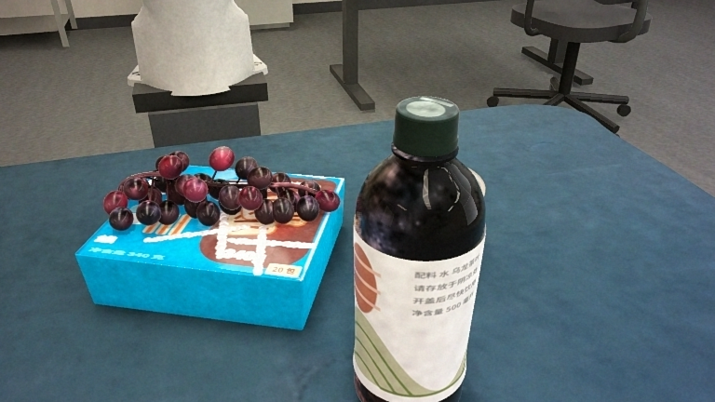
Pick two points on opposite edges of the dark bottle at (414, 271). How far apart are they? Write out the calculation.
Actual span ≈ 6.4 cm
Edges: (353, 271), (479, 272)
Span in the image = √((479 - 353)² + (272 - 271)²) = 126 px
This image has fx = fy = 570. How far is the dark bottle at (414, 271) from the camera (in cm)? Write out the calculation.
Distance = focal length · actual span / span in the image = 570 · 6.4 / 126 = 29.0 cm
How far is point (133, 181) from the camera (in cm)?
40.9
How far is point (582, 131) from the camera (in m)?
0.682
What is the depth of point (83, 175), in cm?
58.8
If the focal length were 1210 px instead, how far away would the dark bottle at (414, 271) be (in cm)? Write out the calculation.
Distance = focal length · actual span / span in the image = 1210 · 6.4 / 126 = 61.5 cm
